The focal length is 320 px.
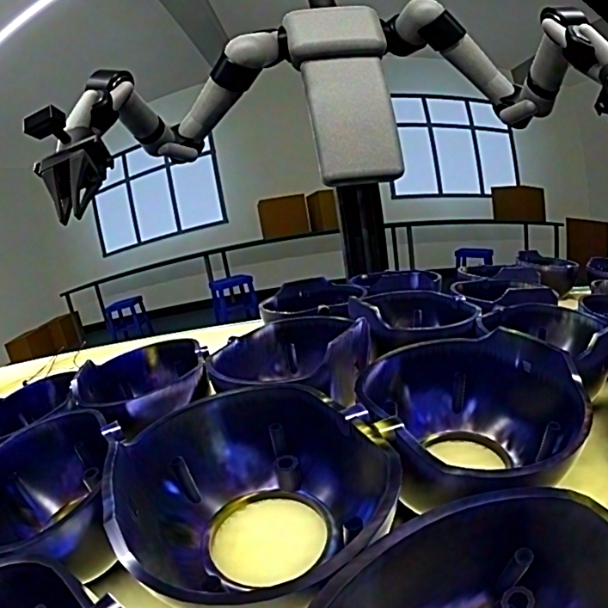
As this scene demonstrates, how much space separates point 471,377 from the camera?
10.2 cm

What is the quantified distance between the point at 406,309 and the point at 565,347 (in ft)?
0.304

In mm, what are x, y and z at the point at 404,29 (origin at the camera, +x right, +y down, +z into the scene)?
(209, -574, 469)

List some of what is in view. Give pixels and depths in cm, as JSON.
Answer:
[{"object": "dark blue shell", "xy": [163, 492], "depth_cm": 7.0}]

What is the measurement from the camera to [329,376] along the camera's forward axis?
0.096 meters

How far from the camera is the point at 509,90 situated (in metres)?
0.469

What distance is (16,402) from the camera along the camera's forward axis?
0.380ft

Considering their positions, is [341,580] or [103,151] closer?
[341,580]

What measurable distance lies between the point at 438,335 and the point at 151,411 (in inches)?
4.33

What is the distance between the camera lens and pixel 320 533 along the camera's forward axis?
0.069 m

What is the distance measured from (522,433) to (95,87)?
0.604m

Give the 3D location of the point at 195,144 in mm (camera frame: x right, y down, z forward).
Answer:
(-234, -370, 635)

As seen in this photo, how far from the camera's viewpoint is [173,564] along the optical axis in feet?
0.169

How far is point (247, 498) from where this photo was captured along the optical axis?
0.081 metres

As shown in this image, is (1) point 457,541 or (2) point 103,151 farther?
(2) point 103,151

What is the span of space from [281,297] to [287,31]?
0.625 metres

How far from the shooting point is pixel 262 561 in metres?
0.061

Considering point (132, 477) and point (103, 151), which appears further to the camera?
point (103, 151)
